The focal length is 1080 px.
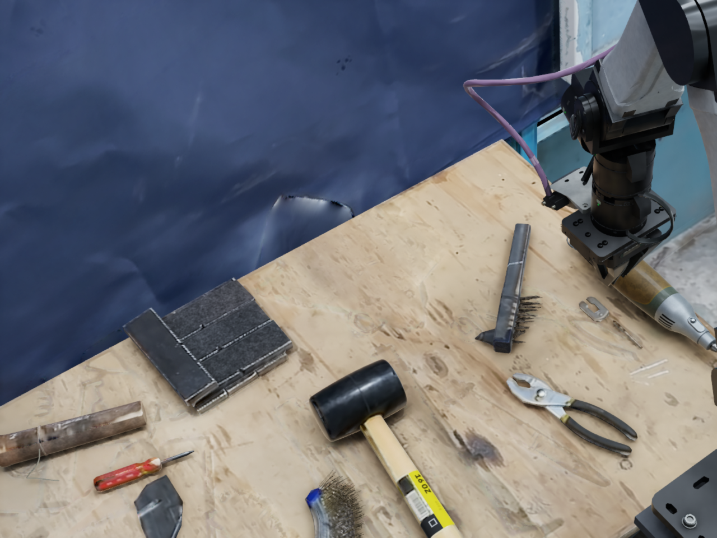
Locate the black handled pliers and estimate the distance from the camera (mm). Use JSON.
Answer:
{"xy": [543, 393], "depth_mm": 1212}

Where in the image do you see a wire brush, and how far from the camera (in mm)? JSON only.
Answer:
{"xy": [330, 505], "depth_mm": 1151}

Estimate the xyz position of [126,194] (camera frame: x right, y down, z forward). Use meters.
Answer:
(-0.272, -0.087, 1.266)

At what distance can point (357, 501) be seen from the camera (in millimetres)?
1168

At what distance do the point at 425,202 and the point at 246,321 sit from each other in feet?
0.983

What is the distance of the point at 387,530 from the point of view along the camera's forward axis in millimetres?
1141

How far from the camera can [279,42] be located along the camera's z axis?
48.83 inches

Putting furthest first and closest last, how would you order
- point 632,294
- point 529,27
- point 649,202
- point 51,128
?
point 529,27 → point 632,294 → point 51,128 → point 649,202

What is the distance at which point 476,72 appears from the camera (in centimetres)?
144.4

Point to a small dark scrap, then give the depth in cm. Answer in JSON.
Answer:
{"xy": [159, 499], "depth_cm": 119.5}

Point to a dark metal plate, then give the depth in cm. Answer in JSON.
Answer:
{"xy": [221, 367], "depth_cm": 127.4}

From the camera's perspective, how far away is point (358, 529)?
114.6 cm

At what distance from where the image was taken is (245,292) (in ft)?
4.409

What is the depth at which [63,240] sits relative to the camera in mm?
1261

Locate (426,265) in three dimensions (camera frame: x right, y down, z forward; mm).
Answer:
(86, -4, 1367)

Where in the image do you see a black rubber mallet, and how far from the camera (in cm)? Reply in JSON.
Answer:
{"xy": [352, 394], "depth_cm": 118.5}

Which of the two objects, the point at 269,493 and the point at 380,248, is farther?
the point at 380,248

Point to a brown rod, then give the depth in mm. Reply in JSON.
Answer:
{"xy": [11, 448], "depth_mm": 1227}

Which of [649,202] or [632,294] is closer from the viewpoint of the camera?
[649,202]

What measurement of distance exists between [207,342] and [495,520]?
40.7 centimetres

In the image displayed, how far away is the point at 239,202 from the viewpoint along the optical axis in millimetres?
1372

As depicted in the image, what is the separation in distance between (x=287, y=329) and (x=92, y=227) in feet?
0.867

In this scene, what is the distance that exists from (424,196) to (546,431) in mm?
392
